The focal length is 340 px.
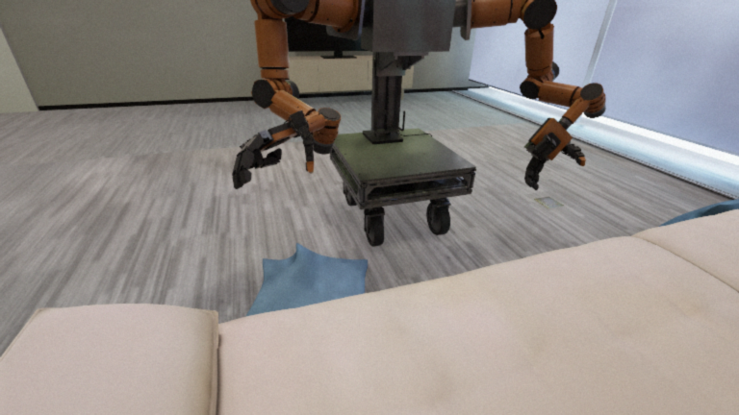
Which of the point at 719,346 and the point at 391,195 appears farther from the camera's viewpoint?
the point at 391,195

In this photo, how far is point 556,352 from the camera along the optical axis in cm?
66.0

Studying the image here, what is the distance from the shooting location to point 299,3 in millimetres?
1067

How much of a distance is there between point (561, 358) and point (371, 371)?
36.1cm

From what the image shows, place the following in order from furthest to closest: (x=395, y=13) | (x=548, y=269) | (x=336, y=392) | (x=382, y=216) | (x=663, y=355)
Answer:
(x=382, y=216) > (x=395, y=13) > (x=548, y=269) > (x=663, y=355) > (x=336, y=392)

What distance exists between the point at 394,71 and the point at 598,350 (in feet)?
4.41

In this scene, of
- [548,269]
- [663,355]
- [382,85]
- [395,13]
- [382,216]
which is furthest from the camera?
[382,85]

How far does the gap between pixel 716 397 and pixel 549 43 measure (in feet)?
4.16

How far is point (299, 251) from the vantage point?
1235 millimetres

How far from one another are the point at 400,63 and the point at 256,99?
0.72 meters

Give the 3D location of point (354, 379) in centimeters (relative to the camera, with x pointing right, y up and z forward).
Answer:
(-2.6, -30.2, 59.9)

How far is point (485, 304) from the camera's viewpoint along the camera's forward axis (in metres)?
0.77

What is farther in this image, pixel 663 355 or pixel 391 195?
pixel 391 195

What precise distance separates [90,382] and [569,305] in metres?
0.88

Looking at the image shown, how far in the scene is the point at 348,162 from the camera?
59.64 inches

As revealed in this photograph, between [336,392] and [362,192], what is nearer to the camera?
[336,392]

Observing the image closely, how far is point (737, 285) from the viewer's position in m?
0.86

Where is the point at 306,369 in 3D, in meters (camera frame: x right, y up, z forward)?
(-0.113, -0.292, 0.616)

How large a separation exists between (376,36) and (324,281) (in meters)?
0.93

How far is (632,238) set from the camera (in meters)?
1.04

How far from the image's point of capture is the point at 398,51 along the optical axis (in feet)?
4.42

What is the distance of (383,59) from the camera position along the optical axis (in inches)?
58.79

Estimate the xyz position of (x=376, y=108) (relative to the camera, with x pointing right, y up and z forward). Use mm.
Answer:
(36, 491, 1686)
